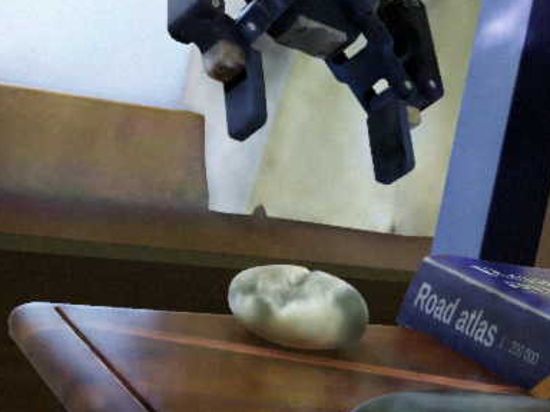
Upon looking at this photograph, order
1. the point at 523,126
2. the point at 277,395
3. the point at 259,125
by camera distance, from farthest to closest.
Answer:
1. the point at 523,126
2. the point at 259,125
3. the point at 277,395

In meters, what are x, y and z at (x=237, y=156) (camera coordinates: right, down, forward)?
(-0.036, -0.047, 1.265)

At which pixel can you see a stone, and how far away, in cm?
(285, 305), 53.3 cm

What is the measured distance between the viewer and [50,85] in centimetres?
120.9

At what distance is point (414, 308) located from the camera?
63.4cm

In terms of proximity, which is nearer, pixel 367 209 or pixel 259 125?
pixel 259 125

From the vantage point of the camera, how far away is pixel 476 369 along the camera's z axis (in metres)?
0.566

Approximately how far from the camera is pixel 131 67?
1235mm

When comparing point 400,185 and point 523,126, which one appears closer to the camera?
point 523,126

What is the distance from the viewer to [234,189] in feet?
4.204

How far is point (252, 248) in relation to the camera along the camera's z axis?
1318mm

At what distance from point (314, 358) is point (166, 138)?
734 millimetres

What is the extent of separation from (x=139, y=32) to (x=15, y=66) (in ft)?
0.393

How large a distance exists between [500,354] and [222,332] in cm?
12.2

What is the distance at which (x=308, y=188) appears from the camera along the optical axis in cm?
131.7

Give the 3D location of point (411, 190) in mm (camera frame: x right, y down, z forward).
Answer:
(142, -16, 1354)

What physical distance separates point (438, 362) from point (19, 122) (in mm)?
698

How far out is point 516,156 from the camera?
103.6 cm
